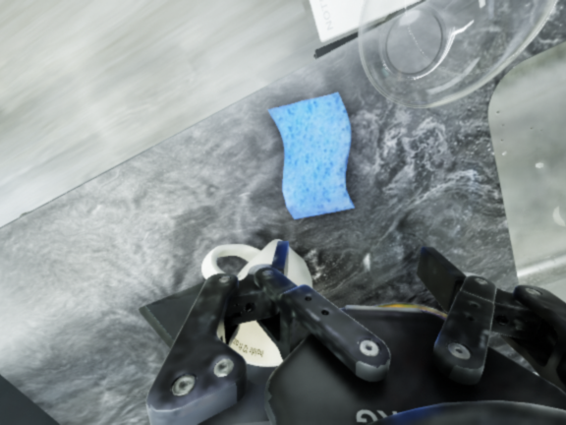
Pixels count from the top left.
the spot at x=507, y=280 vs the blue sponge at pixel x=311, y=157 nearer camera:
The blue sponge at pixel x=311, y=157
3D distance between the blue sponge at pixel x=311, y=157 and the spot at x=83, y=81:
134.7 centimeters
the spot at x=83, y=81 depth:
111.2 centimeters
real distance the spot at x=154, y=45 to the spot at x=523, y=384:
134.9 centimeters
range to the spot at x=154, y=45:
102.7 centimeters
the spot at x=85, y=371 camera range:
42.8 centimeters
the spot at x=513, y=389 vs the spot at x=202, y=65 closest:
The spot at x=513, y=389
dist the spot at x=85, y=371 to the spot at x=507, y=280:
66.2 centimeters
